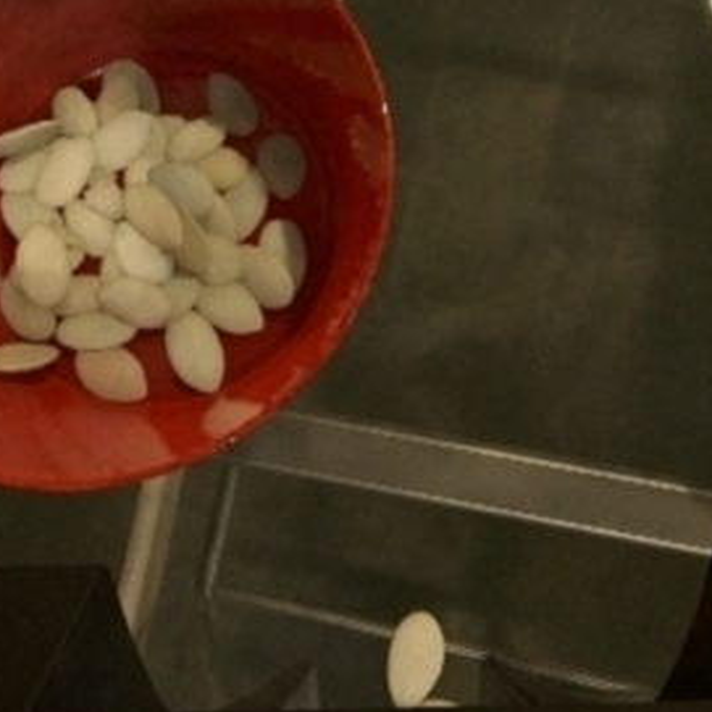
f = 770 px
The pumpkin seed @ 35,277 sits 184 mm from the camera.
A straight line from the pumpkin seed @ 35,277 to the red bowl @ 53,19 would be 62 mm long.
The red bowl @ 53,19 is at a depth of 172 mm.
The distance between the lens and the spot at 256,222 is 186 mm.
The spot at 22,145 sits 186 mm from the camera.
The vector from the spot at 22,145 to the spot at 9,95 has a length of 13 mm.
